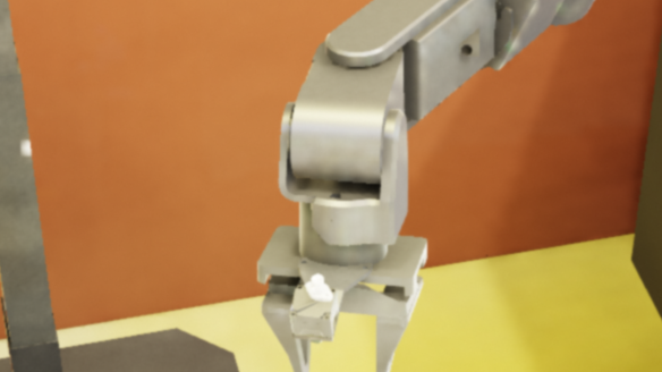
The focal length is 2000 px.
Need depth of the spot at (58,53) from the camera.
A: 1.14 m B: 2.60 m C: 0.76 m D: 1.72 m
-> B
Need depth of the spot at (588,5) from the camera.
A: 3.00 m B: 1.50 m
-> B
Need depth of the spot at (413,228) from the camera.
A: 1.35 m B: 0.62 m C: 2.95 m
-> C
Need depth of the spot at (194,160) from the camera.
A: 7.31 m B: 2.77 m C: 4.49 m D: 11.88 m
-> B
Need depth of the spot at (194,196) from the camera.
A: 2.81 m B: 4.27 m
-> A
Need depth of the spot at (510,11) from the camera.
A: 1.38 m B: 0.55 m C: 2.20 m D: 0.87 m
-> A
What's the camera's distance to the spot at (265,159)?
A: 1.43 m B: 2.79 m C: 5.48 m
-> B
